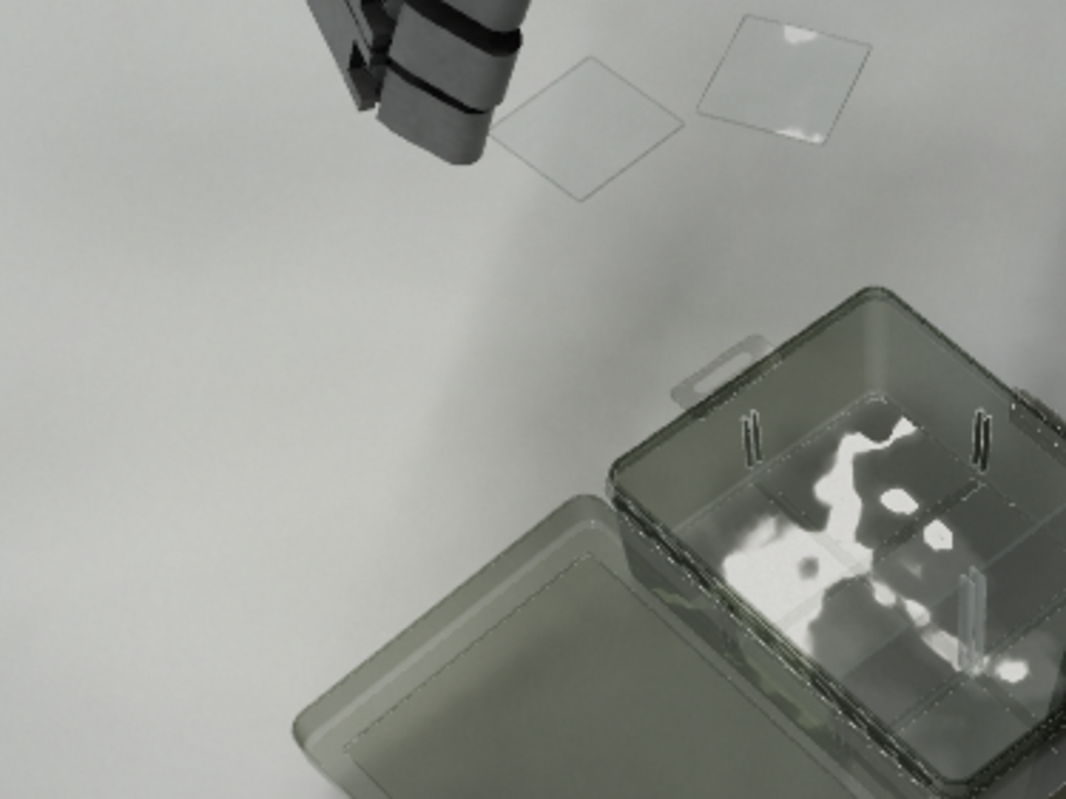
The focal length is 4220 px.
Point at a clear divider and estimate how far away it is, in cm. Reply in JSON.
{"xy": [743, 89], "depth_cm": 146.4}
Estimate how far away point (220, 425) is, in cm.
136.6
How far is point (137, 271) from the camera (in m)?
1.411
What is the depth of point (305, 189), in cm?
143.6
